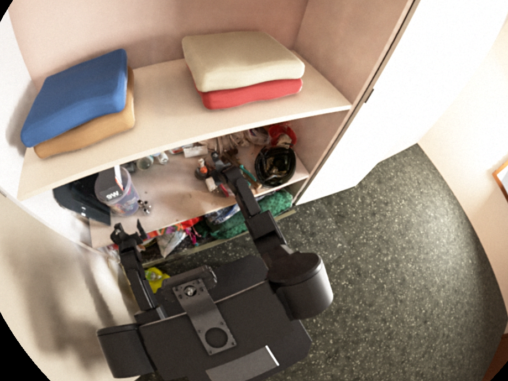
Measure how far the red coil @ <288, 131> and the black cable coil @ <263, 169> are from each other. Use centimeters.
approx. 22.9cm
Hey, which is nearer the camera, the black cable coil @ <263, 169> or the blue folded cloth @ <86, 93>?
the blue folded cloth
What is the width of the black cable coil @ <263, 169>? Use centimeters.
approx. 21.8cm
